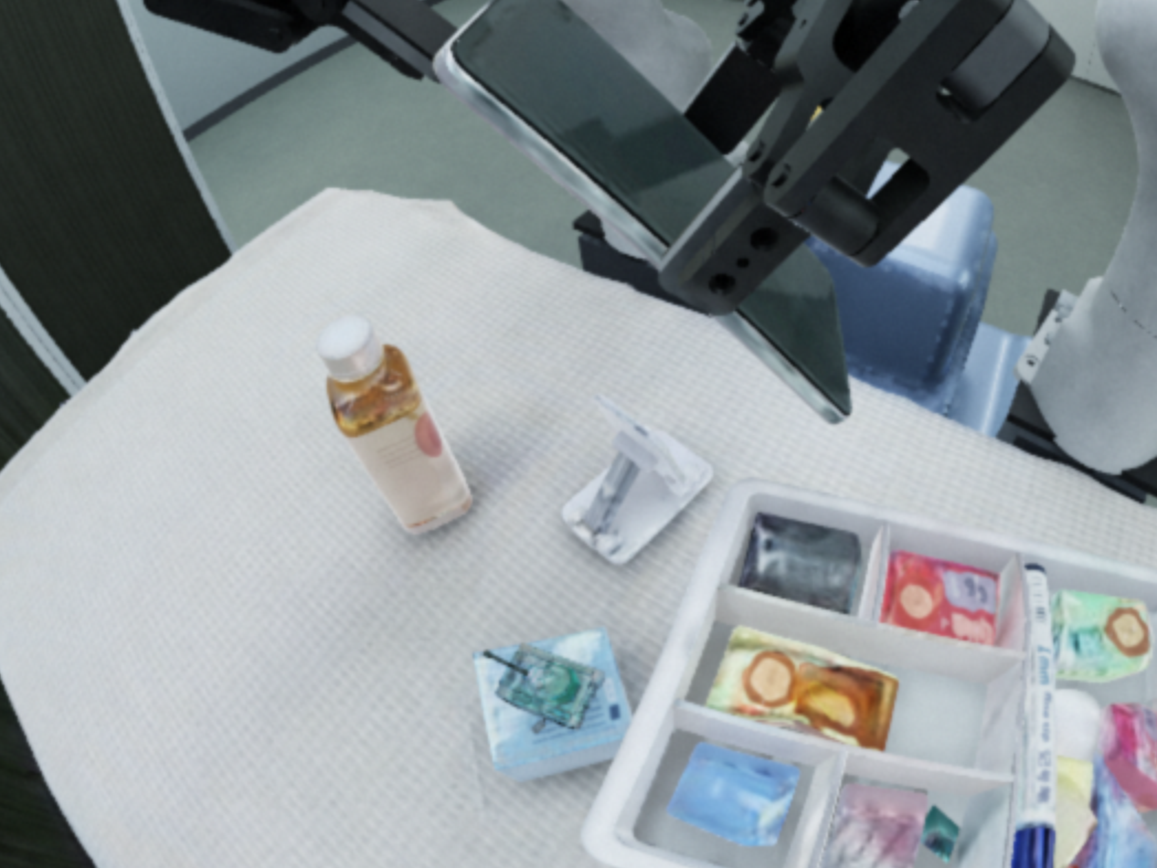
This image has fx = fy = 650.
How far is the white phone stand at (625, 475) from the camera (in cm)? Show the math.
Actual size ≈ 10.1 cm
Edges: (582, 538), (657, 430)
Size in pixels = sqrt((657 - 582)^2 + (538 - 430)^2) = 131 px
Depth = focal length * actual size / size in pixels = 650 * 10.1 / 131 = 50.1 cm
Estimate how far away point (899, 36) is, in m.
0.091
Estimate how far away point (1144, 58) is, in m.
0.284
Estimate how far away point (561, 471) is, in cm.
51.4
